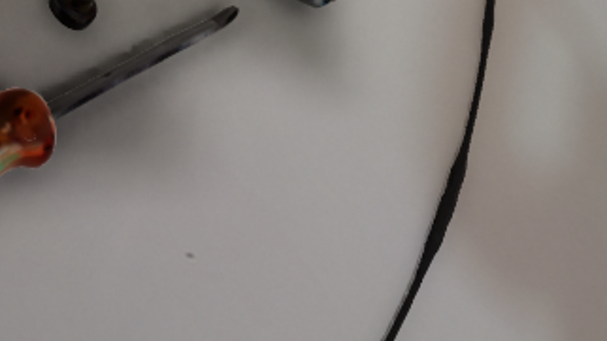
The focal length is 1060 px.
How far back from the lens is the long black wire at pixel (457, 168)?
Options: 43.1 centimetres | 28.9 centimetres

43.1 centimetres

How far back from the lens is the point at (40, 257)?
Options: 57.8 centimetres | 30.8 centimetres | 108.4 centimetres | 16.4 centimetres

30.8 centimetres

How far back from the lens is the point at (4, 32)?
Options: 21.9 centimetres | 33.3 centimetres

33.3 centimetres

